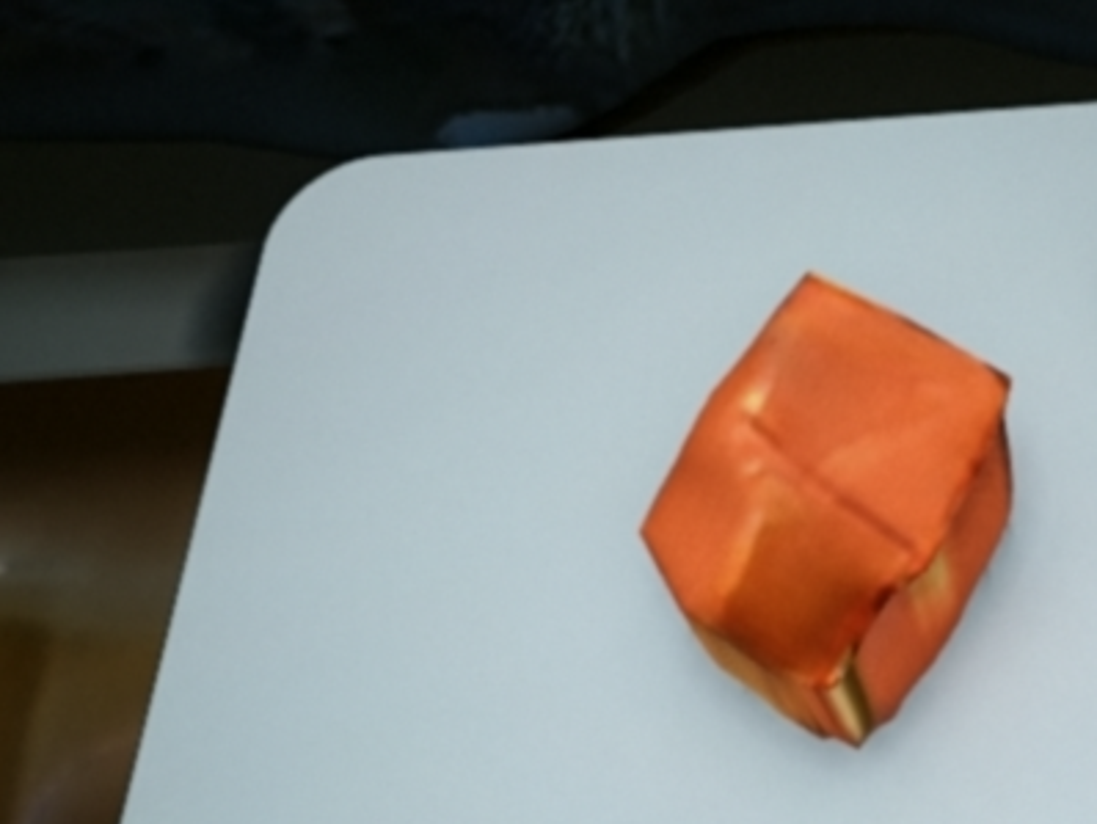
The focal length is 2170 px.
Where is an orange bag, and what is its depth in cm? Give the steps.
Pixel: (861, 480)
Edges: (736, 680), (934, 333)
Apparent size = √((934 - 736)² + (680 - 333)²) = 400 px
Actual size ≈ 9.2 cm
Distance = focal length · actual size / apparent size = 2170 · 9.2 / 400 = 49.9 cm
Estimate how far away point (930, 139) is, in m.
0.590
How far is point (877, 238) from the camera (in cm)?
57.9
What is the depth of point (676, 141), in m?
0.609
